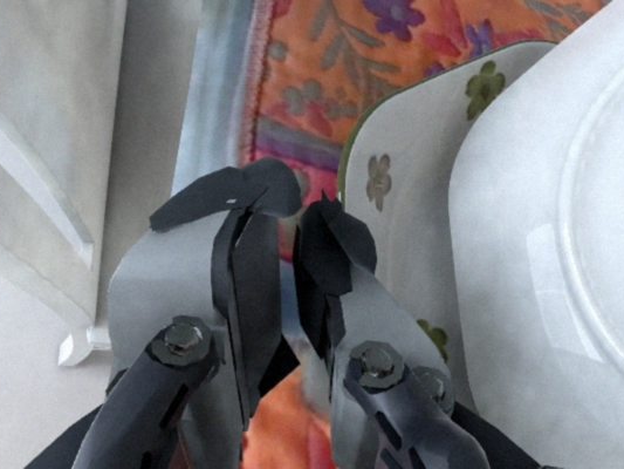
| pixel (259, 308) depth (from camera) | 0.106 m. |
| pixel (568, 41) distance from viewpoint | 0.177 m. |
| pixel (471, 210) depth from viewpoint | 0.172 m. |
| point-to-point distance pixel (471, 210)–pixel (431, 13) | 0.116 m. |
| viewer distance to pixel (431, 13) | 0.241 m. |
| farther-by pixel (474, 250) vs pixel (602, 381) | 0.041 m. |
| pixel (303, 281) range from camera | 0.112 m. |
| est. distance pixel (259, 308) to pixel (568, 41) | 0.144 m. |
